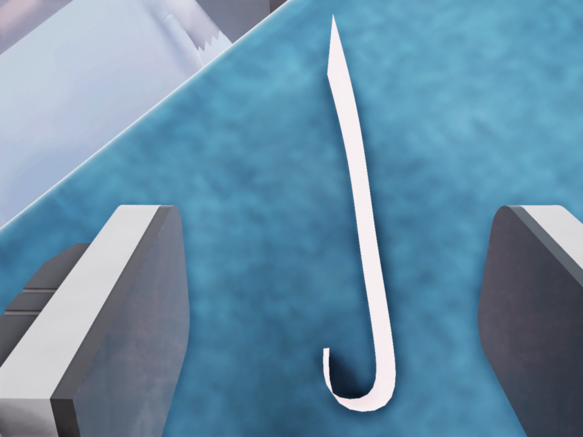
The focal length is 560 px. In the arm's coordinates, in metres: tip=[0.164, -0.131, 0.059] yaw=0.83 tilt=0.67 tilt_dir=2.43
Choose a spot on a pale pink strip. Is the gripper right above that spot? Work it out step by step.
Pale pink strip: pixel (367, 240)
Spot straight below the gripper: (328, 305)
Gap right in the image ≈ 0.005 m
Gap up in the image ≈ 0.009 m
Image right, in the arm's axes = (cos(yaw), sin(yaw)) = (cos(0.83), sin(0.83)) = (0.675, 0.738)
Image up, in the arm's axes = (-sin(yaw), cos(yaw)) = (-0.738, 0.675)
Move = gap right × image right + gap up × image up = 0.005 × (0.675, 0.738) + 0.009 × (-0.738, 0.675) = (-0.003, 0.010) m
Target = tip + move = (0.164, -0.131) + (-0.003, 0.010) = (0.161, -0.121) m
Length of the move = √((-0.003)² + 0.010²) = 0.010 m
Lined up (within 0.02 m)? 0.010 < 0.02, so yes
